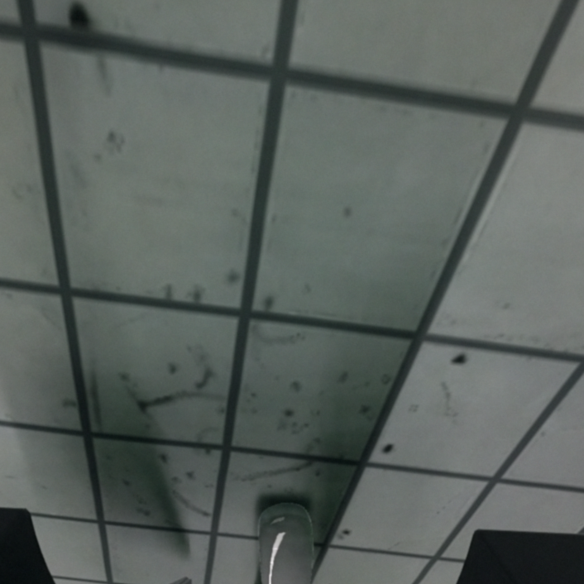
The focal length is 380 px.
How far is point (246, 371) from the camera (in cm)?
9.3
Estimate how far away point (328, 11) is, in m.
0.056
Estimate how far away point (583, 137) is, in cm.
6.3
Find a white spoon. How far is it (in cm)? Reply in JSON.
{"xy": [289, 526], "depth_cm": 11.4}
